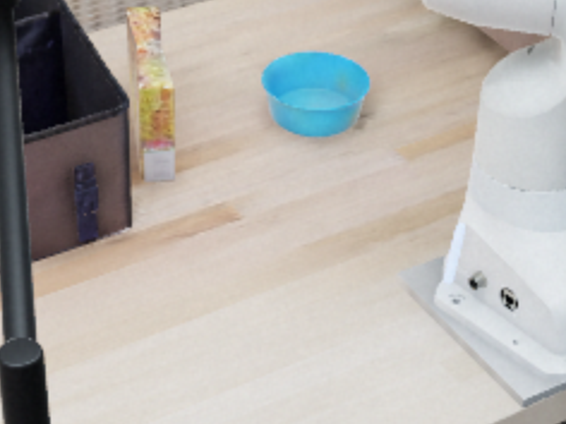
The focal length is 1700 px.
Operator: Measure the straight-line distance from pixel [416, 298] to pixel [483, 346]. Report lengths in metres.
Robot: approximately 0.10 m
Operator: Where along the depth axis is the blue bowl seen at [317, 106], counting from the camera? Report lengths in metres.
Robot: approximately 1.89 m
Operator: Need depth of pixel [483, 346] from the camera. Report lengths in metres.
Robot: approximately 1.56 m
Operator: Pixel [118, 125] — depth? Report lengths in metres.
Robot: approximately 1.62 m
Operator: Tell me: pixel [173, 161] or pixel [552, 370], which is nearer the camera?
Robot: pixel [552, 370]
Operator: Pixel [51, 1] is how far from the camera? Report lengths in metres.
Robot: approximately 1.73 m
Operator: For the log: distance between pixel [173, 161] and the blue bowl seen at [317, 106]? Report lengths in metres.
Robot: approximately 0.21 m
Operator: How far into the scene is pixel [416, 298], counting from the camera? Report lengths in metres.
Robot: approximately 1.62 m
